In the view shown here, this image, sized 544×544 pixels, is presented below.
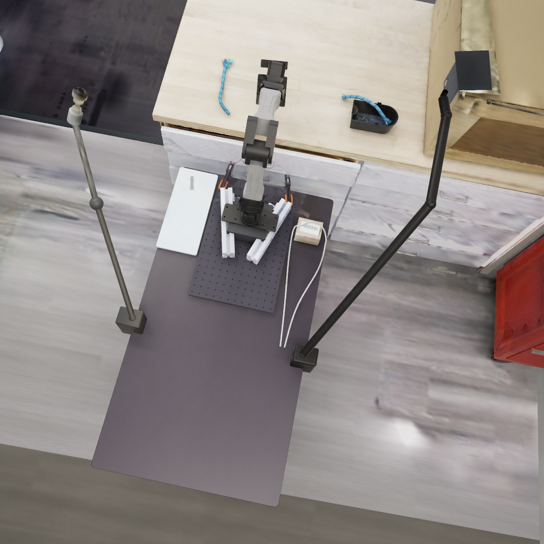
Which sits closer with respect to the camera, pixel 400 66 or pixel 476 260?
pixel 400 66

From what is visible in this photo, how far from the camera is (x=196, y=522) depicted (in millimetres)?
2254

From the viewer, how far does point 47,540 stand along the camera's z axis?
7.168 feet

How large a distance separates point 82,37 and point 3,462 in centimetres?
234.6

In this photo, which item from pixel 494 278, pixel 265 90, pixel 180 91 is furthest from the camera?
pixel 494 278

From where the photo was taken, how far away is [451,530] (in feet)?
7.629

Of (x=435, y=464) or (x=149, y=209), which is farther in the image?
(x=149, y=209)

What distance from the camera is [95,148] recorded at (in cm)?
285.6

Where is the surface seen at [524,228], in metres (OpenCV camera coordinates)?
(1.064, -0.185, 2.242)

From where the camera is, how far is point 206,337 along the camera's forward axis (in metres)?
1.815

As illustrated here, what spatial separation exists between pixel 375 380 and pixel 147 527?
1.195 m

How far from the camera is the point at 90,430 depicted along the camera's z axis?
2.350m

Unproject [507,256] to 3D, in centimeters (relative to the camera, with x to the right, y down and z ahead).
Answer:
(113.4, -7.5, 255.7)

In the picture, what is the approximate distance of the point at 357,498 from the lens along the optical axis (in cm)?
234.1

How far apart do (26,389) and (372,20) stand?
7.186 feet

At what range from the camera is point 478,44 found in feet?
5.739

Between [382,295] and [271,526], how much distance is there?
1.199 metres
